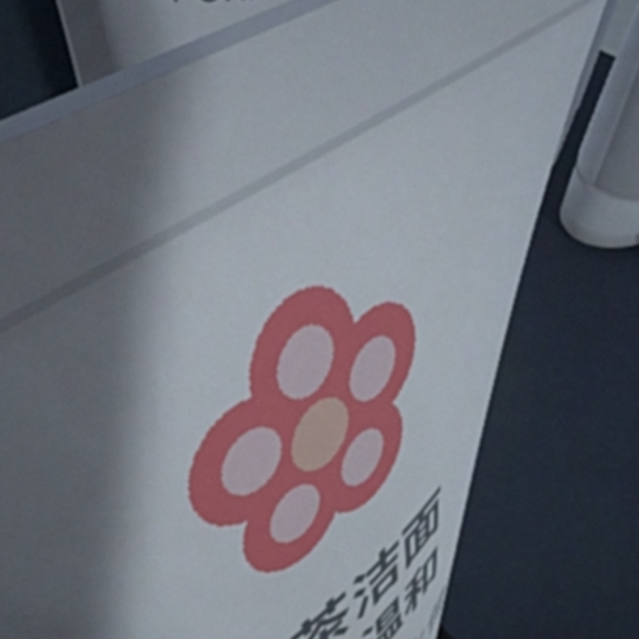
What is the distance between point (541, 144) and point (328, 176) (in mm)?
20

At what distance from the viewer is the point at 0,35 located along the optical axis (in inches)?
10.34

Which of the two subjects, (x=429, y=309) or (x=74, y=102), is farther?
(x=429, y=309)

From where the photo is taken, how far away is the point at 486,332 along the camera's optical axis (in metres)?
0.054

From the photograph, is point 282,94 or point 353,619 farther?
point 353,619

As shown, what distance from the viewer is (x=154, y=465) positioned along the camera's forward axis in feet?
0.109

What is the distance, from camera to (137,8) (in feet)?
0.590

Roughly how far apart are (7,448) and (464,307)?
0.031 m

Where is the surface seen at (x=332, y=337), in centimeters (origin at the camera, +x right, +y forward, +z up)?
(0.1, 3.9, -0.1)

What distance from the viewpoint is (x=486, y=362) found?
0.056 metres

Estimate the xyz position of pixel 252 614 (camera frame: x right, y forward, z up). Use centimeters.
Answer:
(-0.4, 4.3, -1.8)

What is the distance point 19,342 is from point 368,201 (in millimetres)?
19

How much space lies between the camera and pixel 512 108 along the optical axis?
0.148 ft

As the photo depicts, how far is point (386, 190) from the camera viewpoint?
0.128 feet

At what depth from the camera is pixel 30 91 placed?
0.921 ft
